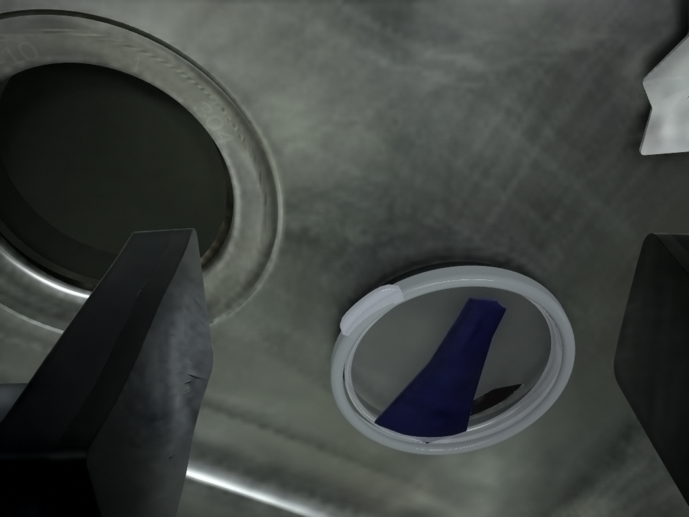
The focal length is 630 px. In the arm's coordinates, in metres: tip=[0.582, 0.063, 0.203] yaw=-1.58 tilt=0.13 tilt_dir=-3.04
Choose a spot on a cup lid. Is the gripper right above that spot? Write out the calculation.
Cup lid: at (430, 356)
Going straight down, the gripper lands at: (370, 37)
Gap right in the picture ≈ 0.024 m
Gap up in the picture ≈ -0.113 m
Picture right, in the arm's axes = (cos(yaw), sin(yaw)) = (cos(-1.58), sin(-1.58)) = (-0.009, -1.000)
Picture up, in the arm's axes = (-sin(yaw), cos(yaw)) = (1.000, -0.009)
Move = gap right × picture right + gap up × picture up = 0.024 × (-0.009, -1.000) + (-0.113) × (1.000, -0.009) = (-0.113, -0.023) m
Goal = tip + move = (0.582, 0.063) + (-0.113, -0.023) = (0.469, 0.040) m
Length of the move = √((-0.113)² + (-0.023)²) = 0.115 m
Lined up (within 0.02 m)? 0.115 ≥ 0.02, so no
